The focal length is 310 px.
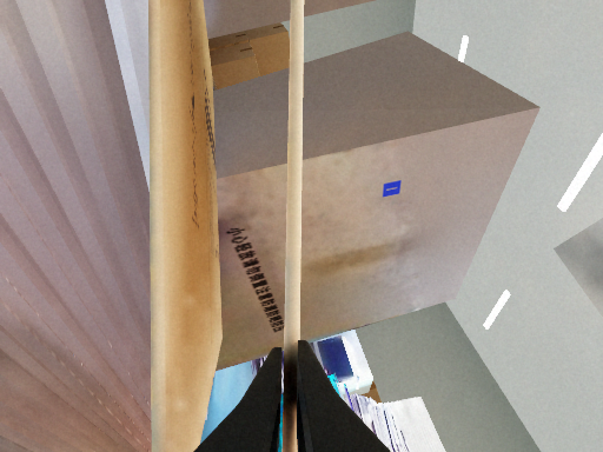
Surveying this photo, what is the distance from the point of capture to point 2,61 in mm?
107

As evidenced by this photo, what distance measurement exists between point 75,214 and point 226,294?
71.7cm

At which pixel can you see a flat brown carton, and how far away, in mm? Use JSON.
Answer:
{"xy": [177, 376], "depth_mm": 128}

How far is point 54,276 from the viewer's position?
0.520 ft

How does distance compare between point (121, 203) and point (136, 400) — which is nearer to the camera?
point (121, 203)

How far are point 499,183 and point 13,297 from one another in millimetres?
845

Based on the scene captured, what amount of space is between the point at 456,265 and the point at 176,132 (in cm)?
98.9

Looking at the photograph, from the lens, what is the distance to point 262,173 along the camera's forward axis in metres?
0.601

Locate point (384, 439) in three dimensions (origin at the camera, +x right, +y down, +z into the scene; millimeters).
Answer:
(374, 962, 1393)

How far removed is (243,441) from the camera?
5.7cm

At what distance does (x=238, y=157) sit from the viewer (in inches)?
25.52

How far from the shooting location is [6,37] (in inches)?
4.11

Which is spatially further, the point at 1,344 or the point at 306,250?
the point at 306,250

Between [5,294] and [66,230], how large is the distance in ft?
0.139

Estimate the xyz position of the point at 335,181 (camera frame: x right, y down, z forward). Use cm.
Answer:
(7.0, -9.2, 64.4)

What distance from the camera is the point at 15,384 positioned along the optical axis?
0.596ft

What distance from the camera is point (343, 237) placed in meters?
0.777

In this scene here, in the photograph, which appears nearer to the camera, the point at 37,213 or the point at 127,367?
the point at 37,213
